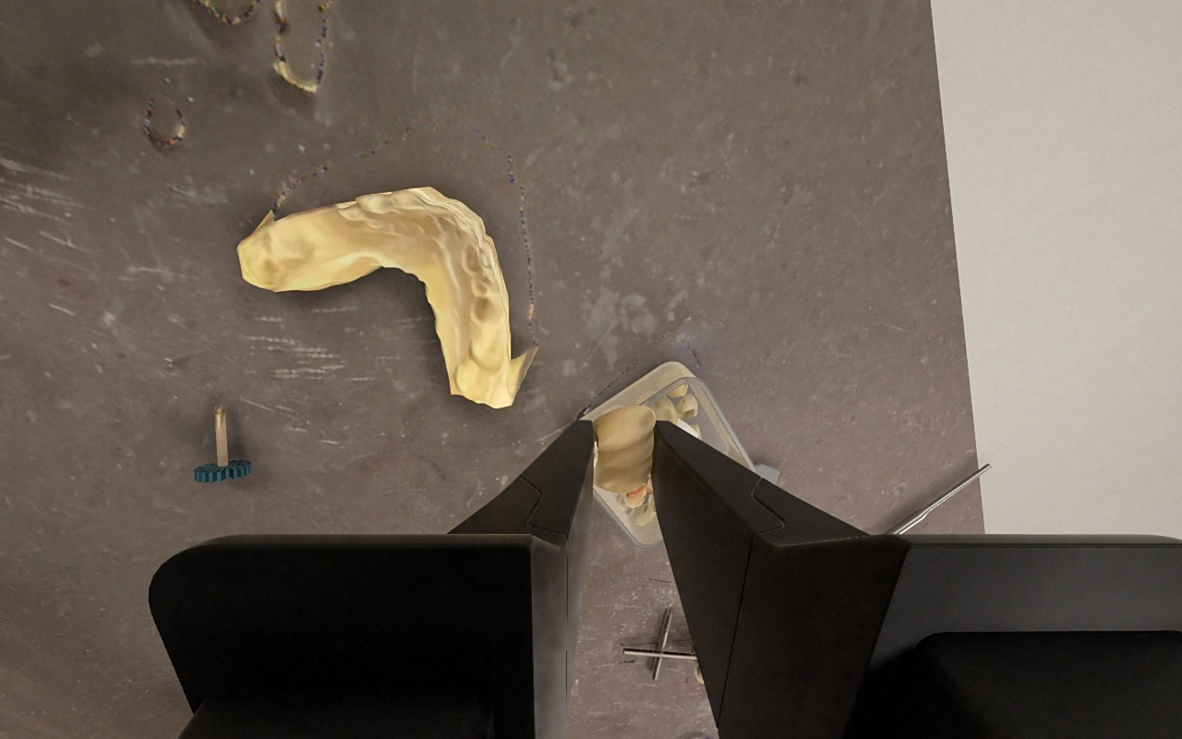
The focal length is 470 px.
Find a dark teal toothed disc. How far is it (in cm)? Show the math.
Position in the image: (207, 475)
Opposite edges: (222, 405), (222, 481)
Size in pixels = 481 − 405 = 76 px
Real size ≈ 2.1 cm
Depth = focal length × real size / size in pixels = 470 × 2.1 / 76 = 13.0 cm
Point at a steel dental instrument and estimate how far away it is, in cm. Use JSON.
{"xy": [896, 529], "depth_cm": 19.6}
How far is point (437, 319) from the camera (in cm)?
12.5
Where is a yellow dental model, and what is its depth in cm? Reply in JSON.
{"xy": [301, 239], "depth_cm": 10.3}
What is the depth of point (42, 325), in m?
0.12
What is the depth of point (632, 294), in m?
0.14
